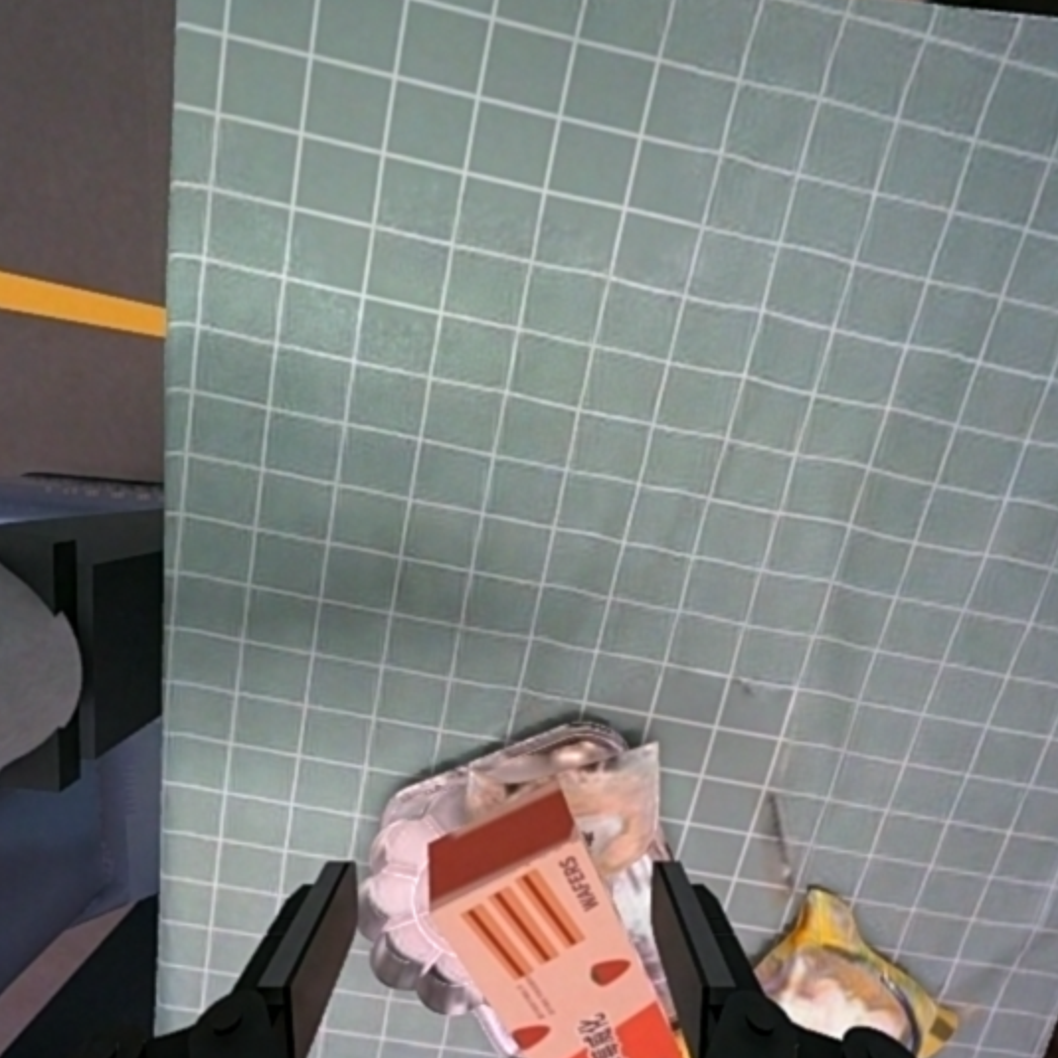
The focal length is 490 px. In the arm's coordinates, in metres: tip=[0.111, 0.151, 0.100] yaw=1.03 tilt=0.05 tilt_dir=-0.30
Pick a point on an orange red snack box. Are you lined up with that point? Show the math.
Orange red snack box: pixel (574, 995)
Spot straight below the gripper: (512, 645)
Gap right in the picture ≈ 0.036 m
Gap up in the picture ≈ -0.191 m
Picture right, in the arm's axes = (cos(yaw), sin(yaw)) = (cos(1.03), sin(1.03)) = (0.515, 0.857)
Picture up, in the arm's axes = (-sin(yaw), cos(yaw)) = (-0.857, 0.515)
Move = gap right × picture right + gap up × picture up = 0.036 × (0.515, 0.857) + (-0.191) × (-0.857, 0.515) = (0.182, -0.068) m
Goal = tip + move = (0.111, 0.151) + (0.182, -0.068) = (0.293, 0.083) m
Length of the move = √(0.182² + (-0.068)²) = 0.194 m
Lined up (within 0.02 m)? 0.194 ≥ 0.02, so no
